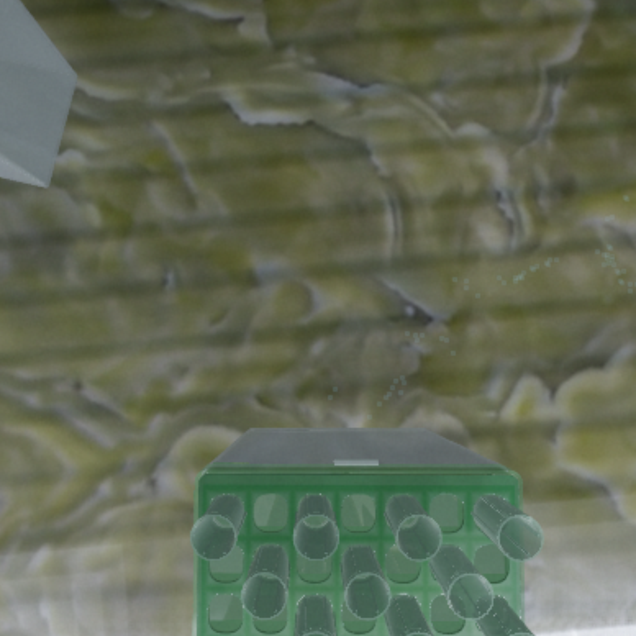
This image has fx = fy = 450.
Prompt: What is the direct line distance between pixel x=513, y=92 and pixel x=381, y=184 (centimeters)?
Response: 11.2 centimeters

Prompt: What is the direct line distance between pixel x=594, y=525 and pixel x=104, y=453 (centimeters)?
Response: 32.9 centimeters

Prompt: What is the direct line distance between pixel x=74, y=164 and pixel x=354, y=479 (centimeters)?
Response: 28.5 centimeters

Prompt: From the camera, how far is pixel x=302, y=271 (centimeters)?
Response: 30.7 centimeters

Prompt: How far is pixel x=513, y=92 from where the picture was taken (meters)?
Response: 0.322 meters

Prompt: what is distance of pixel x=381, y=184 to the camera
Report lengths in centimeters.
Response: 31.4 centimeters

